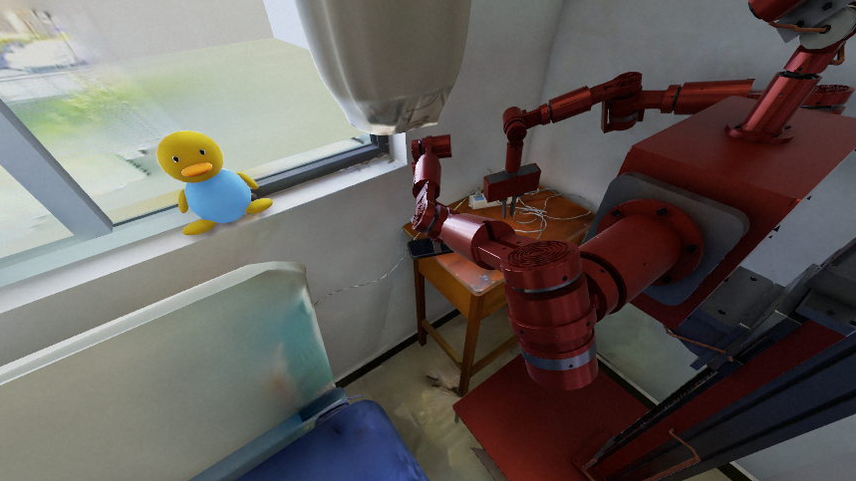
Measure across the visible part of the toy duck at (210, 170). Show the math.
Physical span ~ 20.8 cm
Edges: (196, 131), (229, 221)
Span in pixels = sqrt((229 - 196)**2 + (221 - 131)**2) = 96 px
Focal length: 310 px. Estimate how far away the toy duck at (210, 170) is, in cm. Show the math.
Distance from the camera = focal length * physical span / span in pixels = 310 * 20.8 / 96 = 67.2 cm
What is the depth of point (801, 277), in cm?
45.1
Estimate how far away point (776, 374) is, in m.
0.45
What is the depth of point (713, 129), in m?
0.42
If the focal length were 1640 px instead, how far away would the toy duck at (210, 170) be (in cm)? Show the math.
Distance from the camera = focal length * physical span / span in pixels = 1640 * 20.8 / 96 = 355.3 cm
